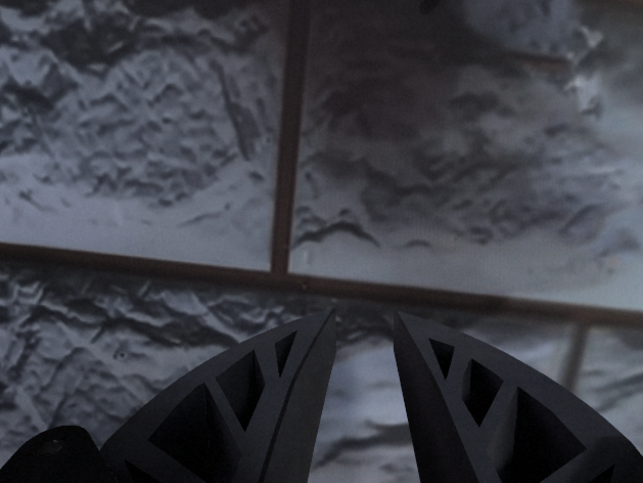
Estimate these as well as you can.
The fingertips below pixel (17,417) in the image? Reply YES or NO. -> NO
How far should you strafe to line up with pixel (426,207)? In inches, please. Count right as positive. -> 0.8
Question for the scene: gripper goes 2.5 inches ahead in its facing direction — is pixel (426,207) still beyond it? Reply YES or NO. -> NO
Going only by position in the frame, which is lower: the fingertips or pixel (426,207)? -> the fingertips
